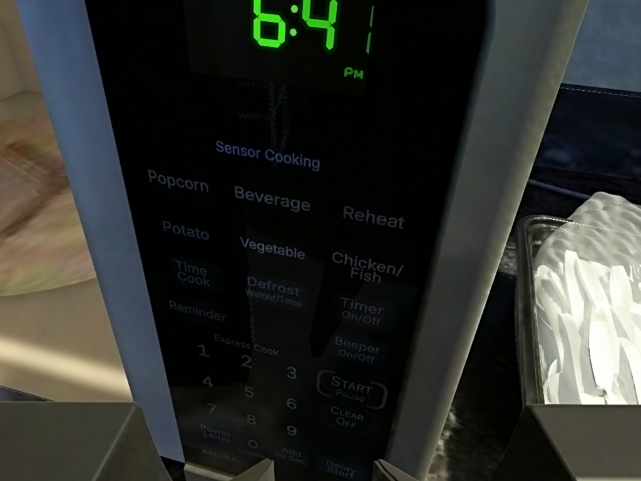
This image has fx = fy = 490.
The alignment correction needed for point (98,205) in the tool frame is 0.084 m left and 0.062 m up.
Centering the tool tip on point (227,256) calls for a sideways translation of 0.027 m left.
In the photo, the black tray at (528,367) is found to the right of the gripper.
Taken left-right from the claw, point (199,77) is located 0.028 m left.
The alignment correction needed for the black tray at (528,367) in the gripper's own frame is 0.117 m right and 0.056 m down.
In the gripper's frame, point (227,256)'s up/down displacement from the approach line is 0.065 m up.
